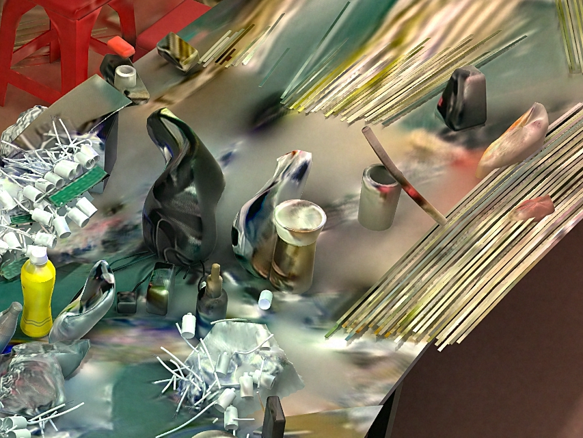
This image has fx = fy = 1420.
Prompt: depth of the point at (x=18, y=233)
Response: Estimated at 9.9 feet.

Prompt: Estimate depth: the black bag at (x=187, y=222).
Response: About 10.1 feet.

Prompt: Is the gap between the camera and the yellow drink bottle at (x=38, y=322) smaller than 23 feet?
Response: yes

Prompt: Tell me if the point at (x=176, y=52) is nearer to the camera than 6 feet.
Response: no

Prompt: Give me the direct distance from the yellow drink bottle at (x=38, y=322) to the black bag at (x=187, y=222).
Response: Roughly 1.4 feet in a straight line.

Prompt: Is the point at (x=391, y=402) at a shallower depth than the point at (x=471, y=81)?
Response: yes

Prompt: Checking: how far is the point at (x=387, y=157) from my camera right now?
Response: Its depth is about 10.4 feet.

